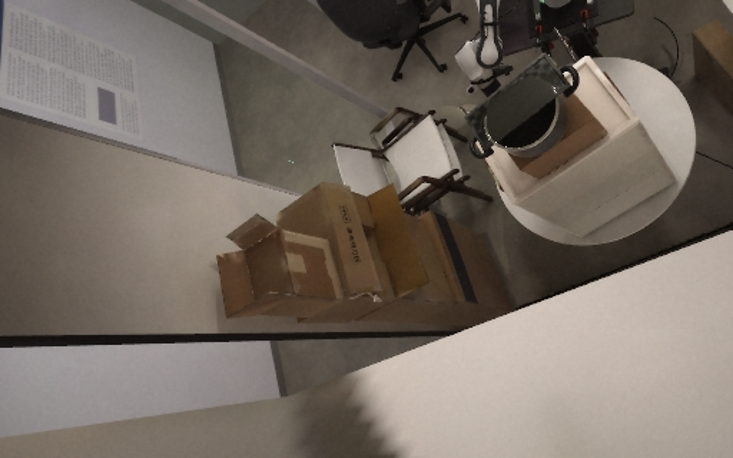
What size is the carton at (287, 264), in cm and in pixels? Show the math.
Physical span ≈ 46.3 cm
Opposite edges: (219, 275), (333, 257)
Span in the image = √((333 − 219)² + (275 − 257)²) = 115 px
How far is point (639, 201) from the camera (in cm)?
231.5
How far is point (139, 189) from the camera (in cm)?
197.8
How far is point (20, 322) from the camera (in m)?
1.470
